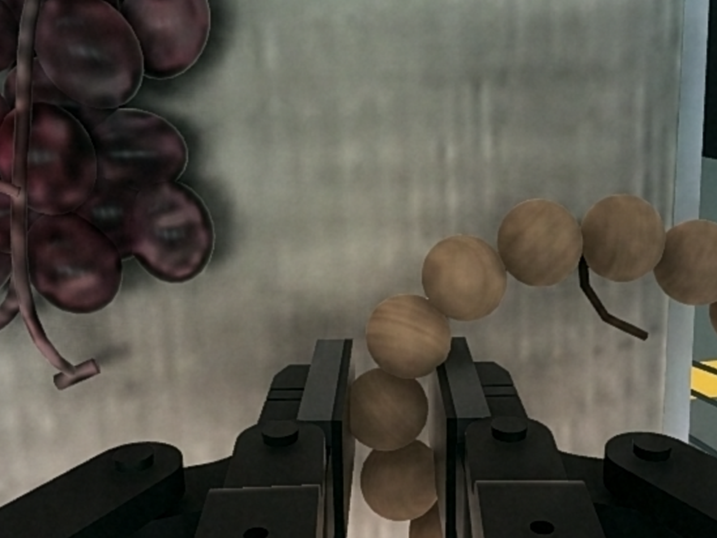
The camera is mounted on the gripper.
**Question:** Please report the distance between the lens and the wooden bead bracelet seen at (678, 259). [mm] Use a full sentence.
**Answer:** The z-distance from the camera to the wooden bead bracelet seen at (678, 259) is 134 millimetres.

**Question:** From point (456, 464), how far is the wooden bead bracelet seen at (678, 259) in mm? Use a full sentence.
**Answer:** The actual distance between point (456, 464) and the wooden bead bracelet seen at (678, 259) is close to 50 millimetres.

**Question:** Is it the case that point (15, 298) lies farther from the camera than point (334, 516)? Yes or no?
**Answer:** Yes.

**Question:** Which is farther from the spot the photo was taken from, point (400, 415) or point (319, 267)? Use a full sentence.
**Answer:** Of point (400, 415) and point (319, 267), the one with the larger depth is point (319, 267).

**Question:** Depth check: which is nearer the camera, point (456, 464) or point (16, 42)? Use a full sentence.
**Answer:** From the camera's viewpoint, the closer of point (456, 464) and point (16, 42) is point (456, 464).

